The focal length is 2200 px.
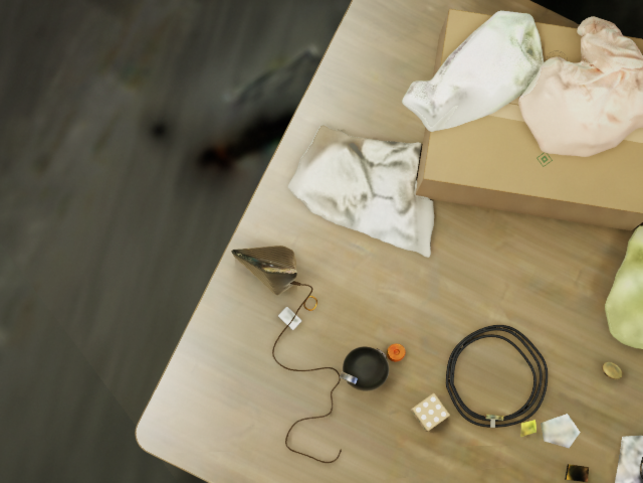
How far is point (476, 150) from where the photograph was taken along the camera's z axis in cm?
437.2

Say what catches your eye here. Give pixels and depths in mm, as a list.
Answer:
- brown cardboard box [510, 166]: 4369 mm
- black cable coil [488, 328]: 4591 mm
- small black round speaker [371, 363]: 4482 mm
- large dark angular speaker [282, 262]: 4473 mm
- beige cube [431, 408]: 4518 mm
- pale pink cloth [599, 101]: 4332 mm

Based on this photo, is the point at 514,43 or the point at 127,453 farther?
the point at 127,453

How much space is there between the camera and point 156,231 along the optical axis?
5.330 meters

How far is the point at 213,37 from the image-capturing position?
17.678ft

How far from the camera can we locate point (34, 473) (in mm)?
5256

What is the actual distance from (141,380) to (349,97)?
103.0cm

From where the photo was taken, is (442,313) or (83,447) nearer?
(442,313)

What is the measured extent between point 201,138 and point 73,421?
74.9cm

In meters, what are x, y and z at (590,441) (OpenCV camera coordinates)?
(0.559, 0.415, 4.574)

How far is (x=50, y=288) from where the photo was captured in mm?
5309

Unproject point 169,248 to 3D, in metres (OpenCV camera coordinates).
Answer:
(-0.369, 0.016, 5.326)

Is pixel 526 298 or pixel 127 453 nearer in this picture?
pixel 526 298

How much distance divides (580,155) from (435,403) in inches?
23.35

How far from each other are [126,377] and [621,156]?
1.487 meters

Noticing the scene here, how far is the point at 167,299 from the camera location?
5.311 metres

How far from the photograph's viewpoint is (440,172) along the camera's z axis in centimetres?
436.5

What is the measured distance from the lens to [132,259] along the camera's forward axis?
5321 millimetres
